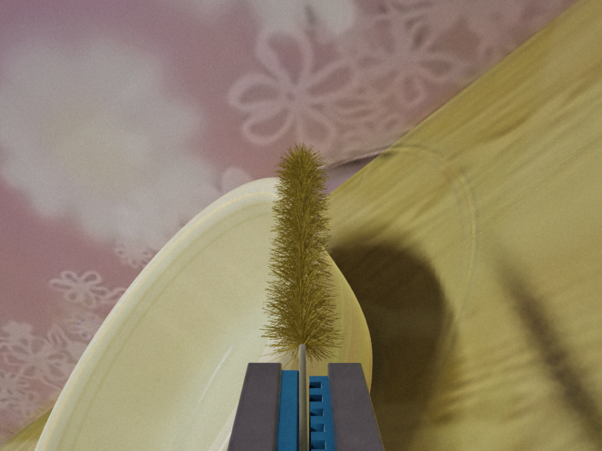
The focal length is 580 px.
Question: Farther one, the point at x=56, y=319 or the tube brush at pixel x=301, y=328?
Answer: The point at x=56, y=319 is further.

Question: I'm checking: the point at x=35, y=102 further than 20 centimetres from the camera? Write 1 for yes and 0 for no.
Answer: 1

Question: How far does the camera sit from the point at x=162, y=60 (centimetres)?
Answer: Close to 40.6 centimetres.

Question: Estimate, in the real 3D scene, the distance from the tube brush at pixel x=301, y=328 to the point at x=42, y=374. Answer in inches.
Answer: Close to 22.0 inches.

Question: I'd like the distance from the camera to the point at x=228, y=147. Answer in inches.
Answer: Looks like 17.1 inches.

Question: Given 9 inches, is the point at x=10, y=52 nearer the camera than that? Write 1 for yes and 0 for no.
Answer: 0

